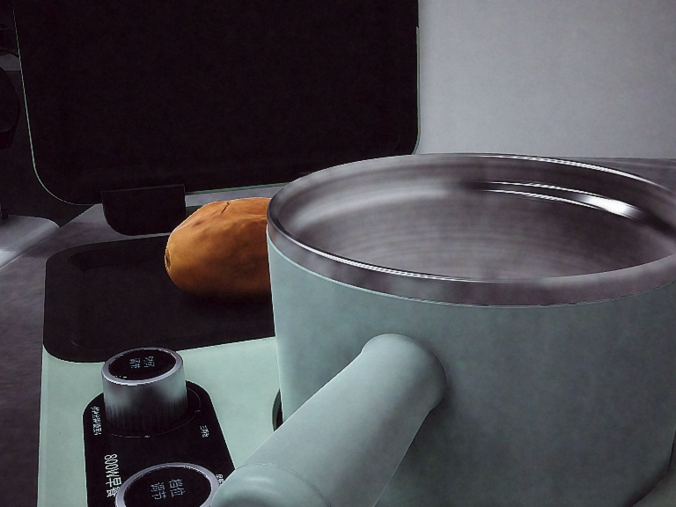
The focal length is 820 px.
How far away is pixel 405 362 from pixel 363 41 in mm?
371

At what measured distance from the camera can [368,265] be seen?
245 millimetres

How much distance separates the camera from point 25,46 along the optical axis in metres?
0.489

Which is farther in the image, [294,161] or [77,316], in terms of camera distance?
[294,161]

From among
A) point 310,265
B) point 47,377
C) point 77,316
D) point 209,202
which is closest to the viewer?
point 310,265

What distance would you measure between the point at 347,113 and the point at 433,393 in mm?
359

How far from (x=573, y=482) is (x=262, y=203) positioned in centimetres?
25.0

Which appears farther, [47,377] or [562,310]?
[47,377]

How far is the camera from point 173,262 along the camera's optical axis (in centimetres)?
43.8

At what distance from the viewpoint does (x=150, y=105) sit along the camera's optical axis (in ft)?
1.732

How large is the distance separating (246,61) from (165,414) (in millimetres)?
289

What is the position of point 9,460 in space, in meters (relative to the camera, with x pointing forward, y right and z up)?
(0.401, -0.162, -0.102)

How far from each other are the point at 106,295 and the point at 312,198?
0.179 metres

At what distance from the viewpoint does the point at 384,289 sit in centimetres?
24.3

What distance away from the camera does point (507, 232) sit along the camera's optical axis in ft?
1.246

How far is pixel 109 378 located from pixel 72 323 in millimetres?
109

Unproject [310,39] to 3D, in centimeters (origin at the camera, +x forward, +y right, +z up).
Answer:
(54.9, -1.9, 14.3)

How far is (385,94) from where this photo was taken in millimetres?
575

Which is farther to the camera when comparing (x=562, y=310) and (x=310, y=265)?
(x=310, y=265)

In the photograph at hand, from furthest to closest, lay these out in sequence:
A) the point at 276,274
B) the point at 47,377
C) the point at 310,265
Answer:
the point at 47,377 → the point at 276,274 → the point at 310,265

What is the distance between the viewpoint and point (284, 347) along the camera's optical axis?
29.3cm

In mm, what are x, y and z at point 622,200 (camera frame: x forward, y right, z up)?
(343, 118, 22)

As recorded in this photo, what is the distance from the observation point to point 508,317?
0.235 meters
